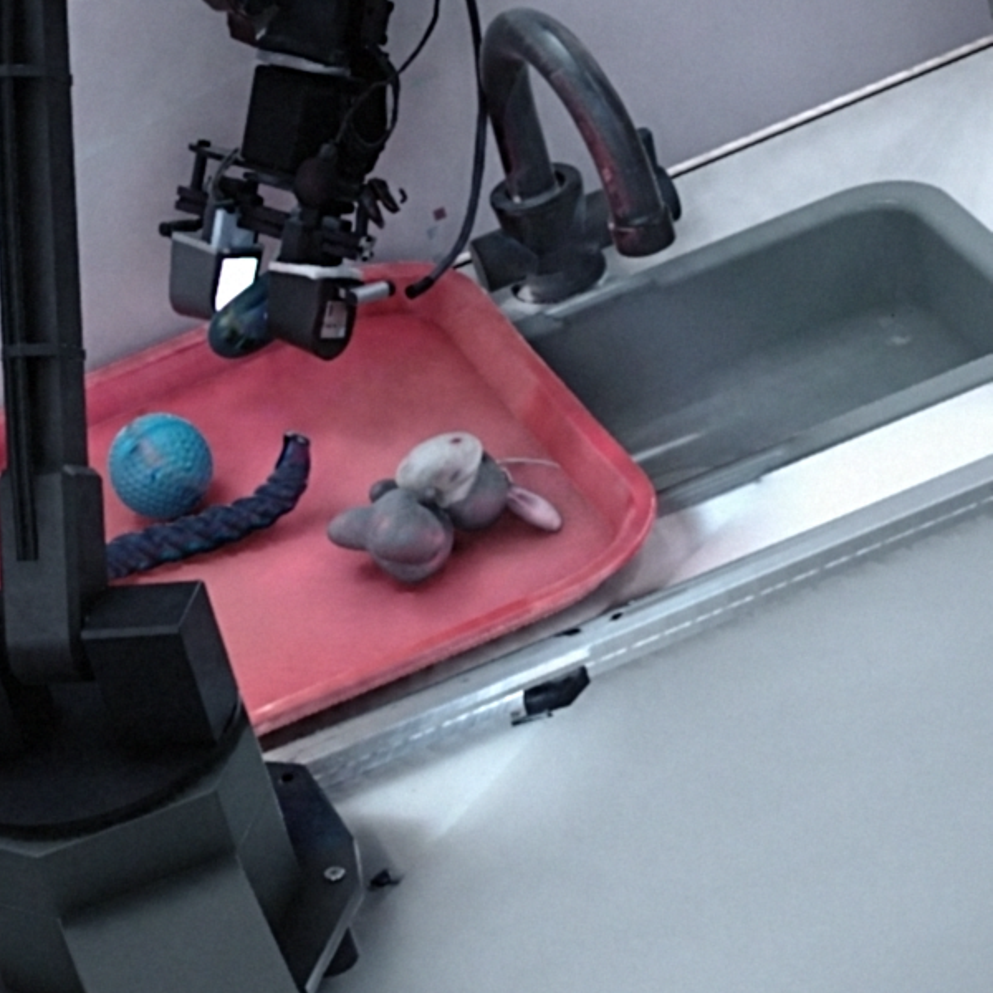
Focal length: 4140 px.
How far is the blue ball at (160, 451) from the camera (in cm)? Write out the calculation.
Actual size ≈ 4.1 cm
Endpoints: (160, 413), (160, 519)
Size in pixels = 519 − 413 = 106 px
Distance from the camera = focal length × actual size / size in pixels = 4140 × 4.1 / 106 = 160.1 cm
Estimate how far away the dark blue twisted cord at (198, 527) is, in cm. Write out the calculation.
Actual size ≈ 8.9 cm
Endpoints: (116, 579), (310, 458)
Size in pixels = √((310 − 116)² + (579 − 458)²) = 229 px
Distance from the camera = focal length × actual size / size in pixels = 4140 × 8.9 / 229 = 160.9 cm
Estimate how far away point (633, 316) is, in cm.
170.2
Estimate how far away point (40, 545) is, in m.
1.317
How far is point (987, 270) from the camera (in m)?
1.638
